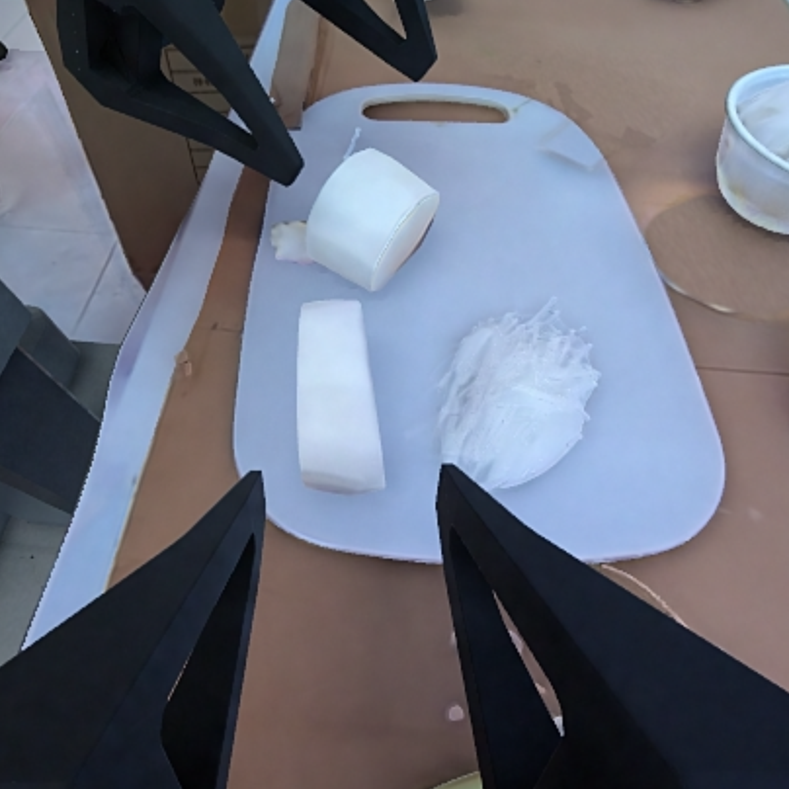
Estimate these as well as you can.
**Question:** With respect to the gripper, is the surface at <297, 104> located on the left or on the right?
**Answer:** Left for the surface at <297, 104>.

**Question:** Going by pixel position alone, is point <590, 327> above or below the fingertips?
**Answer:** In the camera image, point <590, 327> is above the fingertips.

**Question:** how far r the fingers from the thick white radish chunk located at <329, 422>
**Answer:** Estimated at 0.037 metres.

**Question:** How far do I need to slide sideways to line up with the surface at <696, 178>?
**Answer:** From here, 0.221 metres to the right.

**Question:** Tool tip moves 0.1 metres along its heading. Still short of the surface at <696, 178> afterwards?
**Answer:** Yes

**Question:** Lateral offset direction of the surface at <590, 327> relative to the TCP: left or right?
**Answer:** I'd say right.

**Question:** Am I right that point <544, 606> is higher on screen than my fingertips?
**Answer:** No.

